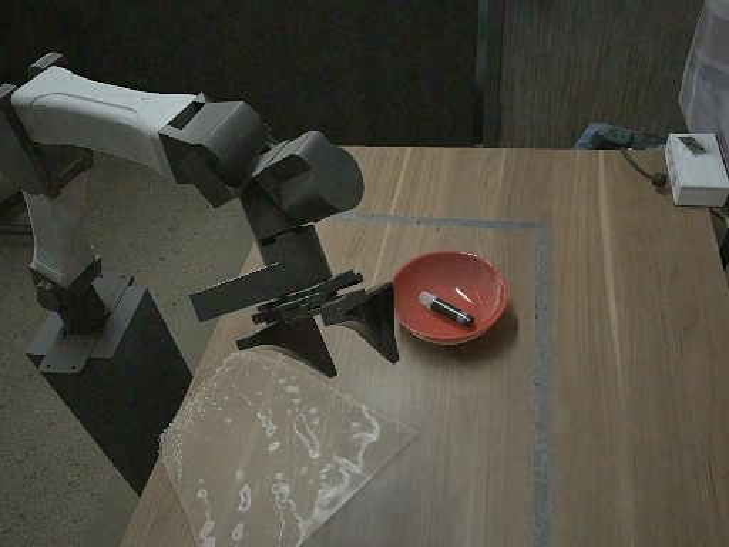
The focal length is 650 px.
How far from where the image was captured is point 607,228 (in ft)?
3.316

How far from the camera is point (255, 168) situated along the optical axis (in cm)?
57.9

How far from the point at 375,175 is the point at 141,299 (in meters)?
0.452

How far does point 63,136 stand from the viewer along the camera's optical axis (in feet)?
2.082

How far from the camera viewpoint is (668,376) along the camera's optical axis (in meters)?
0.816

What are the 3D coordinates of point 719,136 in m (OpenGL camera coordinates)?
(0.582, 0.225, -1.068)

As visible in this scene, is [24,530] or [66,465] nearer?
[24,530]

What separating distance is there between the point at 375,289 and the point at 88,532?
1442mm

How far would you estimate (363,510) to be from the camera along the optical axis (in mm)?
740

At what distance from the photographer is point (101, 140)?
615 mm

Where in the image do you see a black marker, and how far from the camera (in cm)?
(459, 316), 88.9 cm

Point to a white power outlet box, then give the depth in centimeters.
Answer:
(691, 187), 99.8 centimeters

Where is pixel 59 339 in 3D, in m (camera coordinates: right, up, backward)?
(-0.458, -0.099, -0.978)

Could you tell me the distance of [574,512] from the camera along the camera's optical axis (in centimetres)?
71.2

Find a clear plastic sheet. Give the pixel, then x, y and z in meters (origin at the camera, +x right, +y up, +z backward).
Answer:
(254, 467), at (-0.134, -0.236, -0.791)

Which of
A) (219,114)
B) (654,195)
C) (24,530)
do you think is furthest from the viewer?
(24,530)

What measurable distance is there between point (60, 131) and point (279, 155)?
9.48 inches

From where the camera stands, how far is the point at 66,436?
74.15 inches

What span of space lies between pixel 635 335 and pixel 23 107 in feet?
2.510

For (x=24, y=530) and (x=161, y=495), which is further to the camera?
(x=24, y=530)
